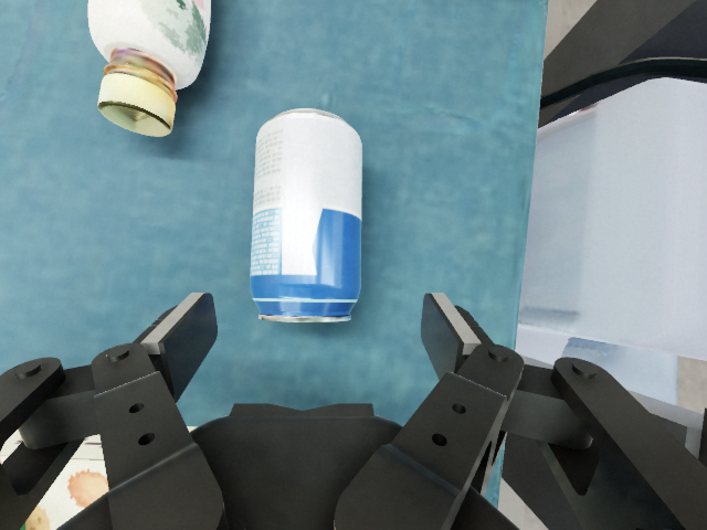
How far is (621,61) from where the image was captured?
0.371m

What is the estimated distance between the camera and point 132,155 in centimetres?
21.8

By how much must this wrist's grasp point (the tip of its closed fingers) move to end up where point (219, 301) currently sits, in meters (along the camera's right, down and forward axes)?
(-0.079, 0.008, 0.078)

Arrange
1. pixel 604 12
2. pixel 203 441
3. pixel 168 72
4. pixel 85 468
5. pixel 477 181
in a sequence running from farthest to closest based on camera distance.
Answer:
1. pixel 604 12
2. pixel 477 181
3. pixel 168 72
4. pixel 85 468
5. pixel 203 441

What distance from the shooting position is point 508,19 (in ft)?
0.803

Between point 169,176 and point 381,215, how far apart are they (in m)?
0.155

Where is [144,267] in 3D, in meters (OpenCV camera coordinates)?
(-0.147, 0.002, 0.211)

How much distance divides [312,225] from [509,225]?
15.1 centimetres

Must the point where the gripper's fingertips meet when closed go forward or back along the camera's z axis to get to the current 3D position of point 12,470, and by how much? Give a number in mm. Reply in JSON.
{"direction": "back", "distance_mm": 65}

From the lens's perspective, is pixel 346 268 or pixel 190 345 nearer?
pixel 190 345

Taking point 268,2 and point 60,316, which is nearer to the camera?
point 60,316

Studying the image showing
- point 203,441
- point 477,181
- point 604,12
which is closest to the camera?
point 203,441

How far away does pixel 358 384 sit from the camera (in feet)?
0.699

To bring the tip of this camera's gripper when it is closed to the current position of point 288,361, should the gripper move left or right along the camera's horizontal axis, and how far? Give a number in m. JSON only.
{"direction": "left", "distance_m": 0.030}

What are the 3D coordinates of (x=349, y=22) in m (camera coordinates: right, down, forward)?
(-0.004, -0.183, 0.237)

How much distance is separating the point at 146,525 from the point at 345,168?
6.16 inches

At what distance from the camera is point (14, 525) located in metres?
0.061

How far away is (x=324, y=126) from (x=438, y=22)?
0.157 metres

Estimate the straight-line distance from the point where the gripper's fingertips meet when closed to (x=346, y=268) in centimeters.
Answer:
3.5

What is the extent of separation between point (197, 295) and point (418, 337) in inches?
5.90

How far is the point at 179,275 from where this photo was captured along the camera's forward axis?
21.2cm

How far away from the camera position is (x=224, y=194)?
0.220 m

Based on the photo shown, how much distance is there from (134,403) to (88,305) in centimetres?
20.5

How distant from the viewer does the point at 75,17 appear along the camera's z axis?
0.225m

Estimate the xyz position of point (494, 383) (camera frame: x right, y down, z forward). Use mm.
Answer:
(32, 28, 75)

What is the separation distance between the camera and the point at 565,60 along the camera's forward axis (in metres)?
0.488
